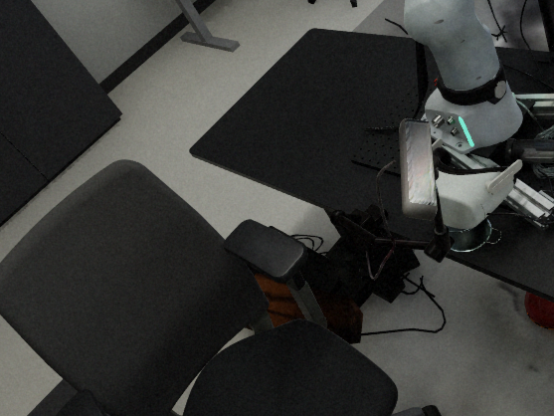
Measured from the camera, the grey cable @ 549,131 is one hundred twenty-three centimetres away.
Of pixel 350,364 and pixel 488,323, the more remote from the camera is pixel 488,323.
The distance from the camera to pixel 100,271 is one hundred thirty-eight centimetres.
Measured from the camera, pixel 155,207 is one hundred thirty-nine centimetres away.
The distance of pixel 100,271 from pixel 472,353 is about one hundred eight centimetres.
